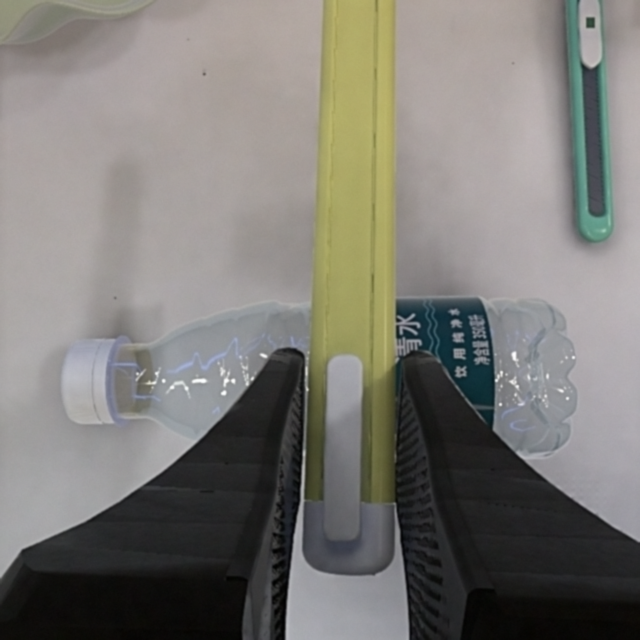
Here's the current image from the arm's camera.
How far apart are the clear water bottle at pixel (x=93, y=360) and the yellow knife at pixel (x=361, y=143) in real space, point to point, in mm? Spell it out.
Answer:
One hundred fifty millimetres.
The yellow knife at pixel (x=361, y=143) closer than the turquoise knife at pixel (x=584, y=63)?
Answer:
Yep.
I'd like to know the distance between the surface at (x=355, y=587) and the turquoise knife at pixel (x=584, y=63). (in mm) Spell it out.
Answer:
Two hundred thirty-nine millimetres.
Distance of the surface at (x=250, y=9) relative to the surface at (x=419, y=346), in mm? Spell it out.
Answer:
One hundred ninety-one millimetres.
